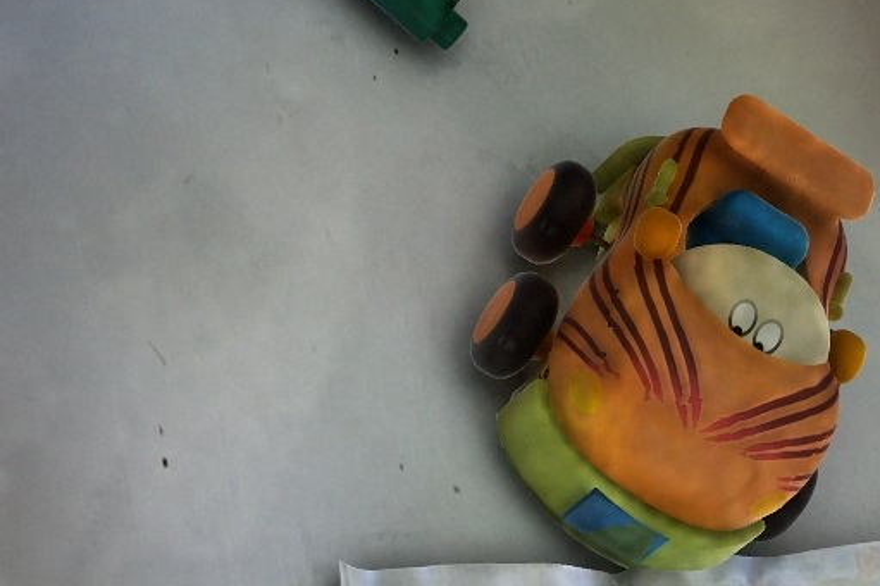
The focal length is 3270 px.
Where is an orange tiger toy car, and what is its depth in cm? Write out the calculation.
Pixel: (672, 474)
Edges: (589, 549), (762, 100)
Size in pixels = √((762 − 589)² + (549 − 100)²) = 481 px
True size ≈ 12.9 cm
Distance = focal length × true size ÷ size in pixels = 3270 × 12.9 ÷ 481 = 87.7 cm
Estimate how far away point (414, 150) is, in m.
0.884
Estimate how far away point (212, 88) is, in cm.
85.7
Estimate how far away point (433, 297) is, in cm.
86.2
